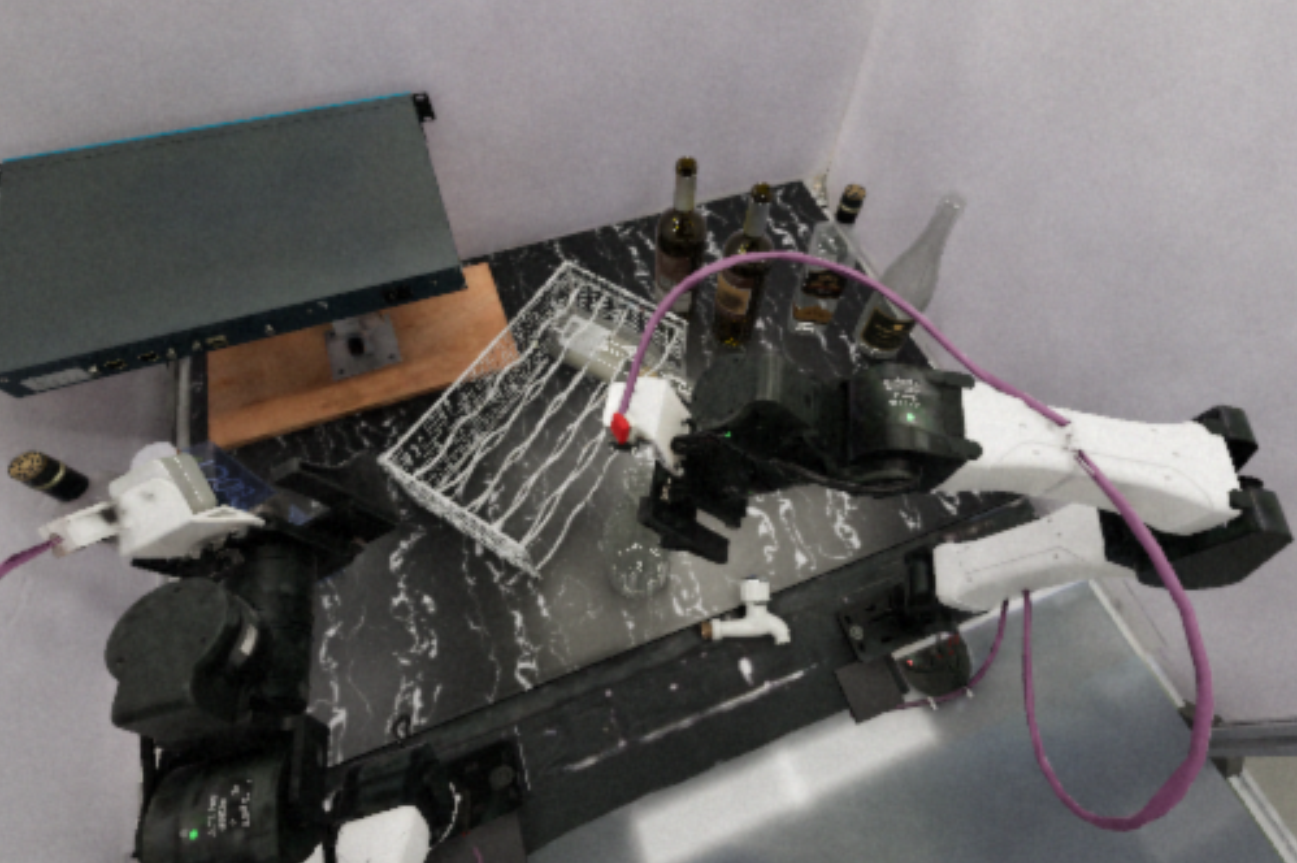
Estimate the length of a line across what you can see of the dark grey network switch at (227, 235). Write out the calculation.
Actual span: about 40.6 cm
Edge pixels: (209, 125), (261, 438)
Apparent span = sqrt((261 - 209)^2 + (438 - 125)^2) = 317 px
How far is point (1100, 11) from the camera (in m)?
0.59
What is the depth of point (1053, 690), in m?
0.76
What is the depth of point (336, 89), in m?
0.77
